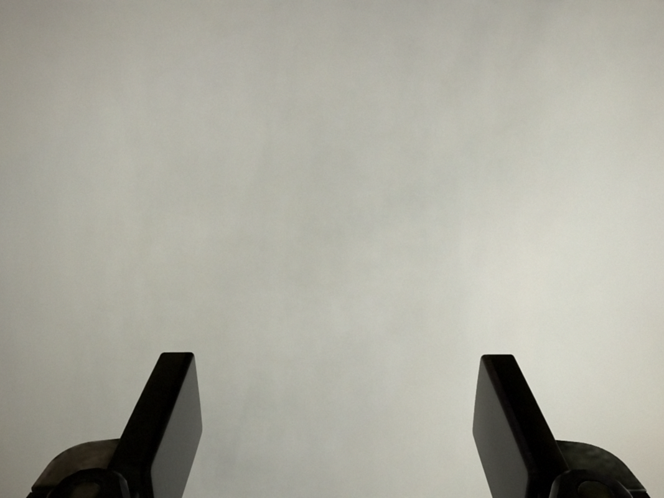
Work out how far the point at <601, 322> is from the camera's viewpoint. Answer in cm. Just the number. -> 55.0
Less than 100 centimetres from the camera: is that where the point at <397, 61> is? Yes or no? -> yes
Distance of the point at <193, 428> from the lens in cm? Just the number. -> 13.4
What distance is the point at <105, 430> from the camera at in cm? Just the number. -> 72.1
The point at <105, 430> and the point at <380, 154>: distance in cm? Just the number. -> 44.4
